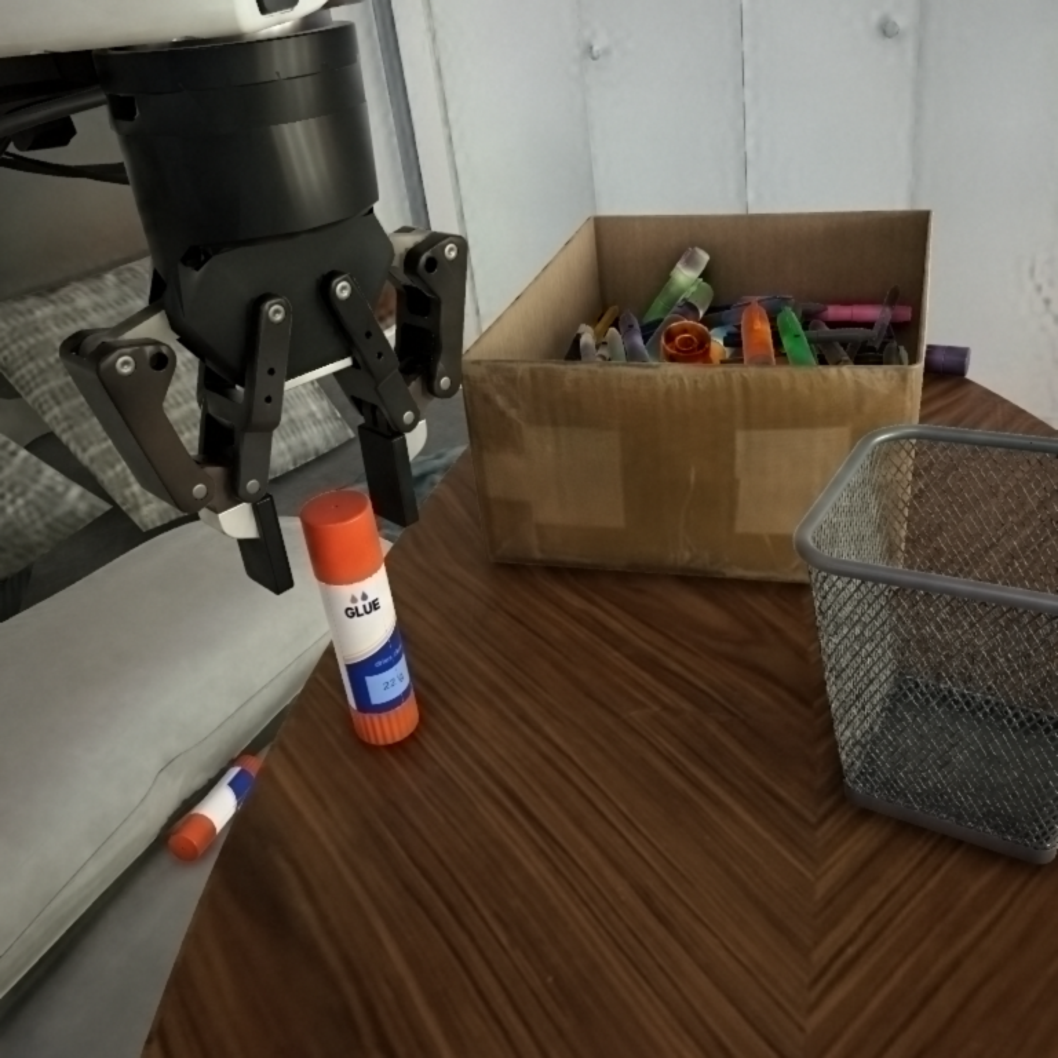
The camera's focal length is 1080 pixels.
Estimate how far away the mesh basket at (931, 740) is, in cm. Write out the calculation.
Real size ≈ 13.9 cm
Edges: (925, 424), (925, 827)
Size in pixels = 827 − 424 = 403 px
Depth = focal length × real size / size in pixels = 1080 × 13.9 / 403 = 37.3 cm
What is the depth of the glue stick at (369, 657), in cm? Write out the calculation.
Real size ≈ 2.6 cm
Edges: (339, 665), (403, 649)
Size in pixels = √((403 − 339)² + (665 − 649)²) = 66 px
Depth = focal length × real size / size in pixels = 1080 × 2.6 / 66 = 42.5 cm
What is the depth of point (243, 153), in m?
0.295
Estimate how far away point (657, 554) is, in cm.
50.9
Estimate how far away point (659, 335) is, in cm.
60.9
